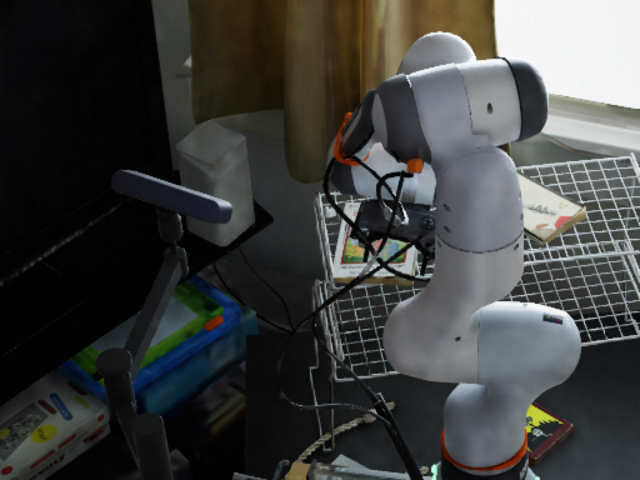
Operator: Depth reading at the white wire shelf at (564, 259)? Round it.
Robot: Approximately 10 ft.
Operator: Distance from the point at (418, 365) to the white wire shelf at (564, 259)? Round it.
Robot: Approximately 2 ft.
Operator: How far off is the point at (541, 123) from whoever took this picture? Round it.
Robot: Approximately 8 ft.
Operator: What's the z-distance of the point at (463, 170) from the camera? Round it.
Robot: Approximately 7 ft.
Operator: Tell me if the point at (396, 445) is nearer to the camera than 10 ft.
Robot: Yes.
Operator: depth from camera for the point at (418, 365)
Round it.
Robot: Approximately 8 ft.
Operator: What's the range from the camera to the point at (339, 406)? Round it.
Robot: Approximately 8 ft.
